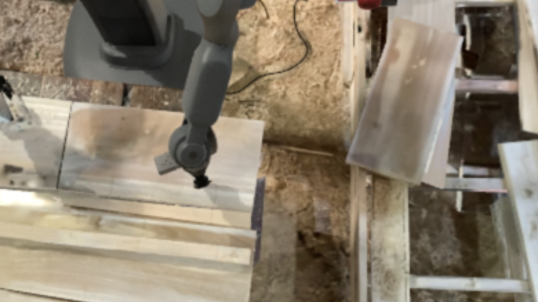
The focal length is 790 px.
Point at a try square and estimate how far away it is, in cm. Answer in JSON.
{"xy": [0, 104], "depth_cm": 214.7}
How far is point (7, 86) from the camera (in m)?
2.087
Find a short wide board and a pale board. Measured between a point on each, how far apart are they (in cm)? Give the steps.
Short wide board: pixel (414, 105), depth ≈ 244.1 cm
Pale board: pixel (523, 168), depth ≈ 239.3 cm
Gap in the image plane ≈ 36.8 cm
Depth gap = 244.1 − 239.3 = 4.8 cm
Distance = √(gap in the image plane² + depth gap²) = √(36.8² + 4.8²) = 37.1 cm
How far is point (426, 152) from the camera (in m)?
2.383
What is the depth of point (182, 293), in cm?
191.2
